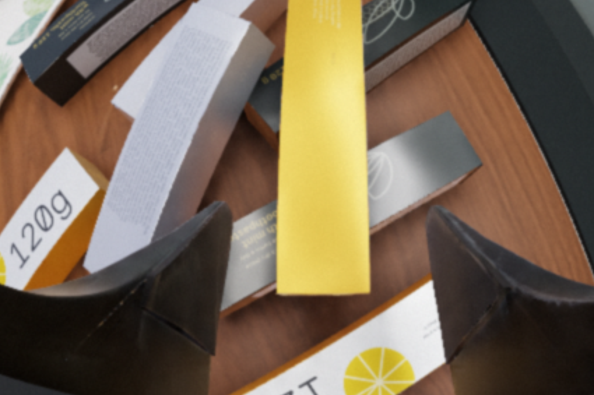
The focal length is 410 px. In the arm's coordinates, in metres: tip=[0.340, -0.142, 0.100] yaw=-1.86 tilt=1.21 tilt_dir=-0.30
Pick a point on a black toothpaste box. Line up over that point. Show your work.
Black toothpaste box: at (446, 161)
Where the gripper would land: (322, 214)
Error right in the image: about 0.069 m
Error up in the image: about 0.039 m
Image right, in the arm's axes = (cos(yaw), sin(yaw)) = (cos(-1.86), sin(-1.86)) = (-0.285, -0.958)
Image up, in the arm's axes = (-sin(yaw), cos(yaw)) = (0.958, -0.285)
Move = error right * image right + error up * image up = 0.069 * (-0.285, -0.958) + 0.039 * (0.958, -0.285) = (0.018, -0.077) m
Goal = tip + move = (0.340, -0.142) + (0.018, -0.077) = (0.358, -0.219) m
Distance to move = sqrt(0.018^2 + (-0.077)^2) = 0.079 m
Already lined up (within 0.02 m)? 0.079 >= 0.02, so no
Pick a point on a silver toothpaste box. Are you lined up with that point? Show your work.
Silver toothpaste box: at (197, 85)
Where the gripper would land: (322, 214)
Error right in the image: about -0.065 m
Error up in the image: about 0.070 m
Image right, in the arm's axes = (cos(yaw), sin(yaw)) = (cos(-1.86), sin(-1.86)) = (-0.285, -0.958)
Image up, in the arm's axes = (-sin(yaw), cos(yaw)) = (0.958, -0.285)
Move = error right * image right + error up * image up = -0.065 * (-0.285, -0.958) + 0.070 * (0.958, -0.285) = (0.086, 0.042) m
Goal = tip + move = (0.340, -0.142) + (0.086, 0.042) = (0.426, -0.100) m
Distance to move = sqrt(0.086^2 + 0.042^2) = 0.096 m
Lined up (within 0.02 m)? 0.096 >= 0.02, so no
